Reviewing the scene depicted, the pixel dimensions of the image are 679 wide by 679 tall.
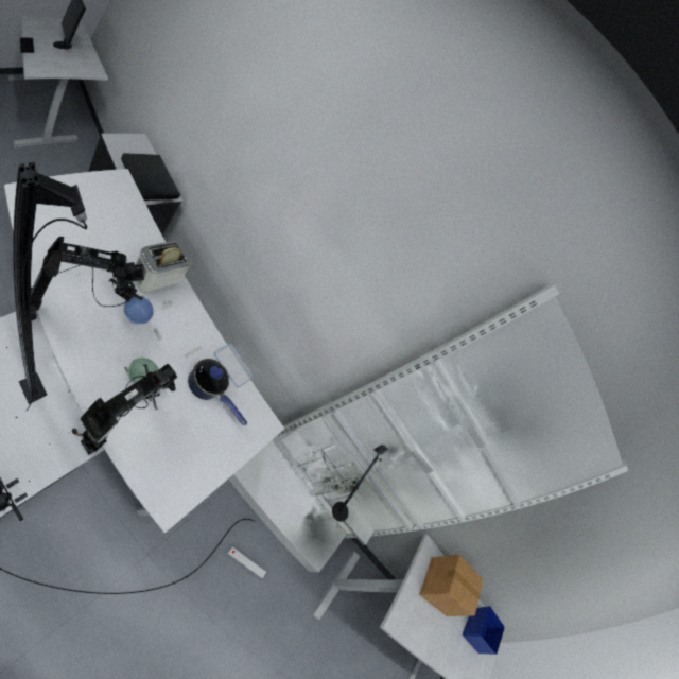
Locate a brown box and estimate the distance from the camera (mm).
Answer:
(441, 586), 1630 mm

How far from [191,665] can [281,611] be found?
74.2cm

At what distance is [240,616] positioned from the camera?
155.3 centimetres

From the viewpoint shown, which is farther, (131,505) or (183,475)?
(131,505)

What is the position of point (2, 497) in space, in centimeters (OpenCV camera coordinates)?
(-99.5, 46.5, 56.5)

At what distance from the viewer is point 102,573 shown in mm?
1180

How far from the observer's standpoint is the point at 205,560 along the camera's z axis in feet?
5.342

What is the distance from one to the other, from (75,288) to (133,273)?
1.372 ft

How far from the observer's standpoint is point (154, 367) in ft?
4.016

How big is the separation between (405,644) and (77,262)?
2459mm

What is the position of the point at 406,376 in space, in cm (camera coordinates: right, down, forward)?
(32.2, 17.5, 159.2)

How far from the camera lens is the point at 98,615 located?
1021mm

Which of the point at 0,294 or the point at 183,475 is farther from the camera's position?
the point at 0,294

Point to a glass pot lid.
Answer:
(213, 382)

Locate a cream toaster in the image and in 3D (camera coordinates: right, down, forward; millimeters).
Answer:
(155,272), at (-793, -290, 1295)

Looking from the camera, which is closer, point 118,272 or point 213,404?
point 118,272

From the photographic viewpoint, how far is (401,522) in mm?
1937

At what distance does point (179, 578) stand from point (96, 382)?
1274mm

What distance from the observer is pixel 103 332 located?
118.0cm

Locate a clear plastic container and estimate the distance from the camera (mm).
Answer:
[227,359], 1506 mm

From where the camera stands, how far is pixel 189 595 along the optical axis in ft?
4.724
